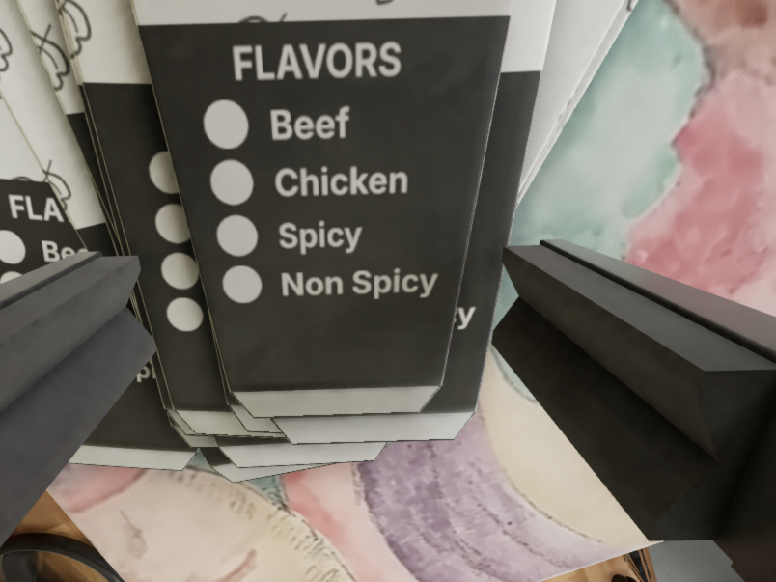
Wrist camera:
[request] Do I correct left or right to get aligned with the spot at pixel (134, 383)?
[reply] left
[request] In the gripper's camera frame: up or down to point at the spot at pixel (134, 383)?
[reply] down
[request] The spot at pixel (498, 520) sits on which side of the fingers, left or right?
[reply] right
[request] Moving forward 8 cm along where it's aimed, does the hand stay short of the spot at pixel (748, 149)?
[reply] No
[request] From the hand camera, give the spot at pixel (498, 520)'s vertical offset from the gripper centerline. [cm] Count up as positive.
[reply] -10.1
[request] What planar move lines the claw up with the spot at pixel (748, 149), no forward motion, in cm? Positive means left and up.
[reply] (-11.4, 2.8)
[request] From the fingertips, how far forward (along the gripper axis) is the spot at pixel (498, 520), in cm?
[reply] 3.2
